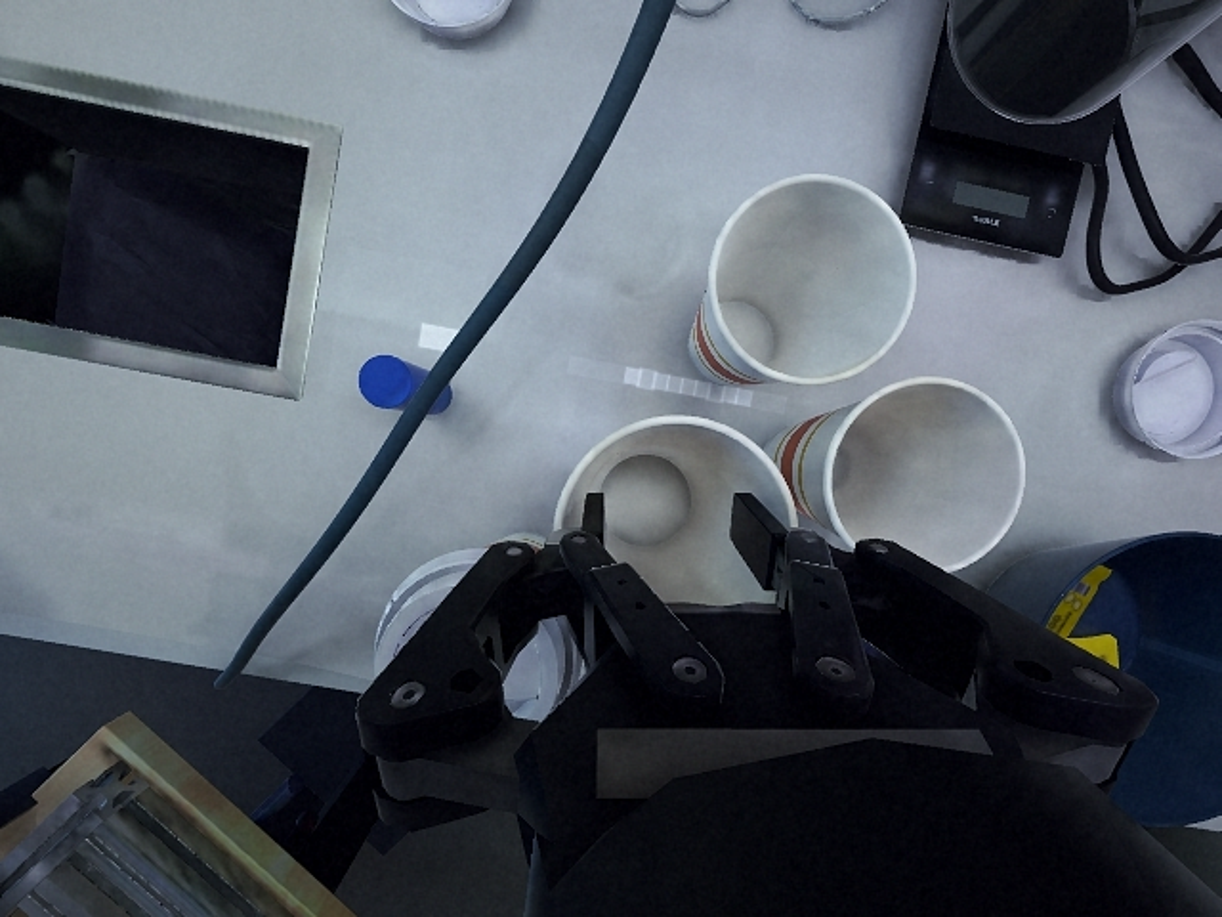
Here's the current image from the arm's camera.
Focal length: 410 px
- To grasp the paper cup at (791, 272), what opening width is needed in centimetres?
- About 8.9 centimetres.
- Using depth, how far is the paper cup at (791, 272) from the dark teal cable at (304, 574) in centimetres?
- About 30.3 centimetres.
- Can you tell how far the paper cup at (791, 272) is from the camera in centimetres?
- About 23.3 centimetres.
